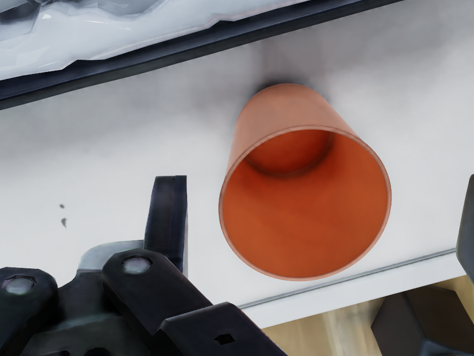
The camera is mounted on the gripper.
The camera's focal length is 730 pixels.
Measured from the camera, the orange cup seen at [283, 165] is 22.2 cm away.
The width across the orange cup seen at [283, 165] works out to 4.7 cm.
